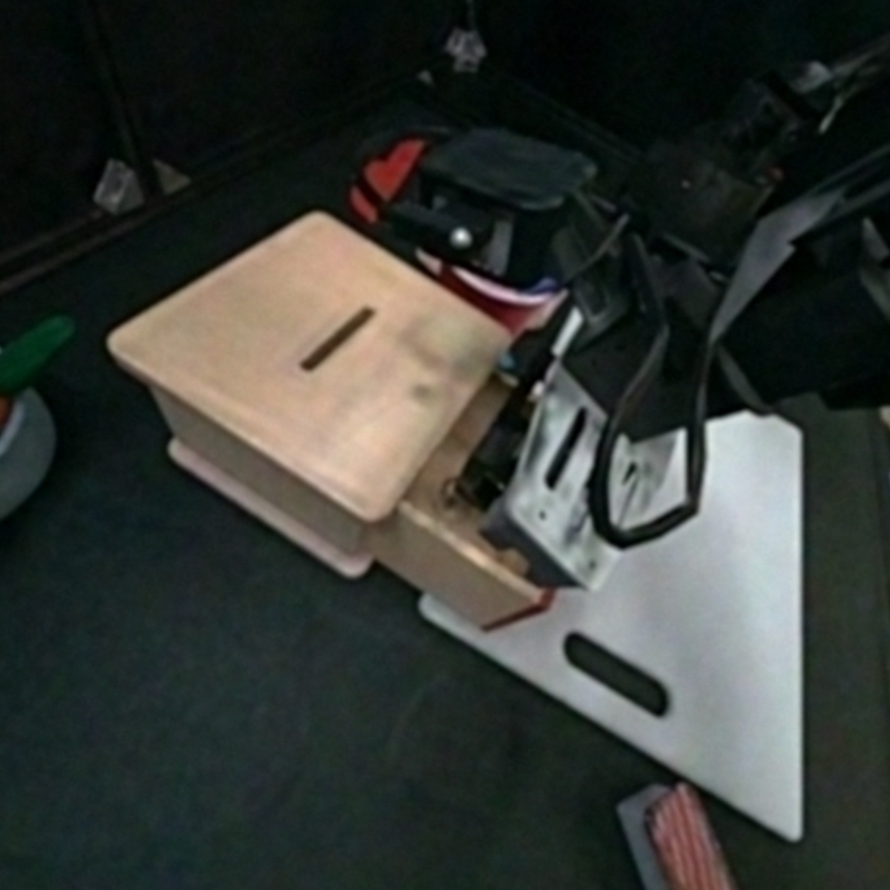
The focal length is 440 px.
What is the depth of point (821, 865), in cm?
27.4
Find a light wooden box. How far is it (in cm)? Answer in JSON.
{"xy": [322, 451], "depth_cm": 19.7}
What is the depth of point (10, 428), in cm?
22.2
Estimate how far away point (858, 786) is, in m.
0.306
